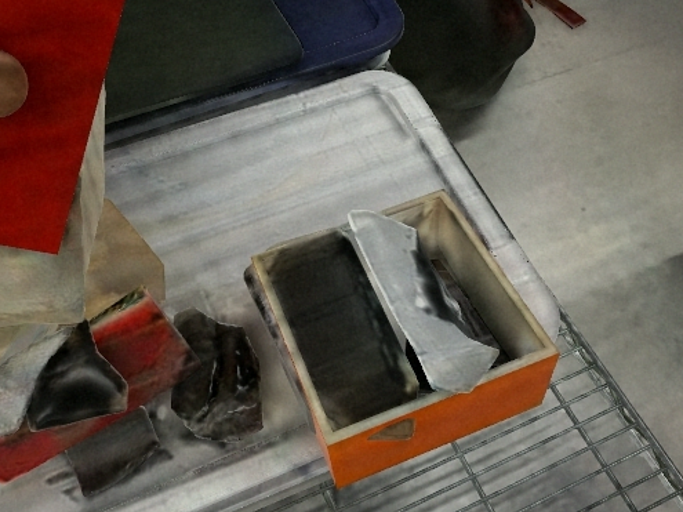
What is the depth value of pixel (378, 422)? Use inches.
14.6

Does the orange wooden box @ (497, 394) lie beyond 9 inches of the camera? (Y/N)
Y

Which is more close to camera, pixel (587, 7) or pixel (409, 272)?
pixel (409, 272)

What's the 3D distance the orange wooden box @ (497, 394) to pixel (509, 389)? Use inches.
0.3

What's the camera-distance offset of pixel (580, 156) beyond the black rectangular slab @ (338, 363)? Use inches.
22.8

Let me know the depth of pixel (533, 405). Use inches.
17.1

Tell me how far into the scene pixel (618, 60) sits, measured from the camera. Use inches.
42.6

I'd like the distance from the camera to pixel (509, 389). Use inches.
15.8

